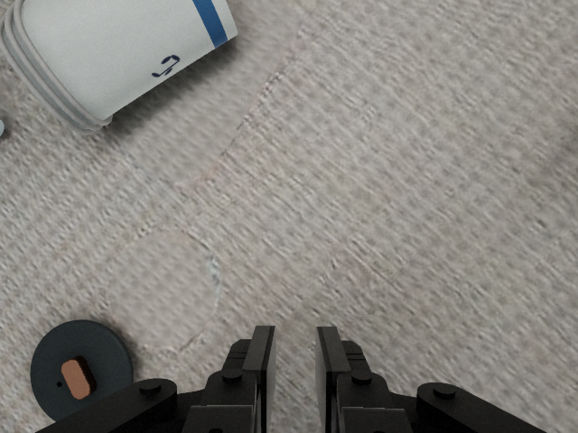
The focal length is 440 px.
With the gripper as reference, pixel (51,295) sits to the left.
In the tool frame, pixel (37,11) is offset from the fingertips by 11.5 centimeters left, 13.4 centimeters up and 6.1 centimeters forward.
Depth-wise, along the approach, pixel (89,125) lies in front of the fingers by 8.6 centimeters.
Relative to the gripper, pixel (89,125) is on the left.
